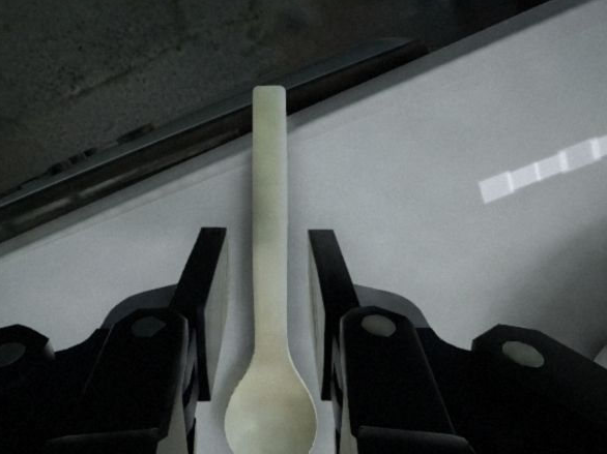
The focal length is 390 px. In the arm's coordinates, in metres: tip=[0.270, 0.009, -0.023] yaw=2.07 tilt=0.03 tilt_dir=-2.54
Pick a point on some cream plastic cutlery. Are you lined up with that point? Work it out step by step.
Cream plastic cutlery: at (289, 416)
Where the gripper would land: (270, 229)
Offset right in the picture ≈ 0.007 m
Offset up in the picture ≈ -0.083 m
Picture right, in the arm's axes = (cos(yaw), sin(yaw)) = (cos(2.07), sin(2.07)) = (-0.479, 0.878)
Picture up, in the arm's axes = (-sin(yaw), cos(yaw)) = (-0.878, -0.479)
Move = offset right × picture right + offset up × picture up = 0.007 × (-0.479, 0.878) + (-0.083) × (-0.878, -0.479) = (0.070, 0.046) m
Target = tip + move = (0.270, 0.009) + (0.070, 0.046) = (0.340, 0.055) m
Length of the move = √(0.070² + 0.046²) = 0.084 m
Lined up (within 0.02 m)? 0.084 ≥ 0.02, so no
